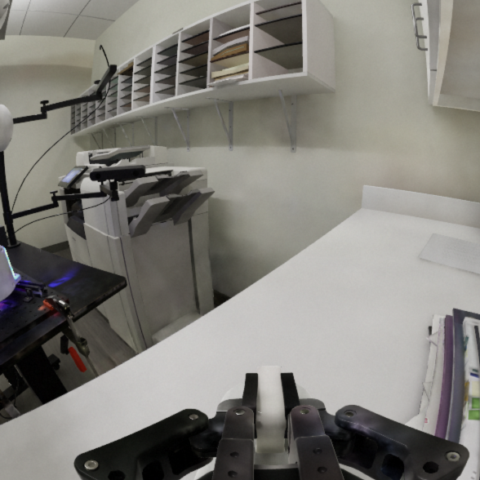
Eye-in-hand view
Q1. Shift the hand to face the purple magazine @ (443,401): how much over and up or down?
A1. About 16.9 centimeters to the right and 7.0 centimeters down.

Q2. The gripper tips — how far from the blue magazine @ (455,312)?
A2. 31.5 centimeters.

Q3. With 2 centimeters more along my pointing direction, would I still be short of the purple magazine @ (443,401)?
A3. Yes

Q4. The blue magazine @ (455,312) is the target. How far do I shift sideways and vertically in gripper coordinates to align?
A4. To line the gripper up with the blue magazine @ (455,312) in its own frame, it should move 27.3 centimeters to the right and 1.9 centimeters down.

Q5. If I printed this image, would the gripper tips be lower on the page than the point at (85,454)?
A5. No.

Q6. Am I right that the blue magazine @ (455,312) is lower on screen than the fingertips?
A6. No.

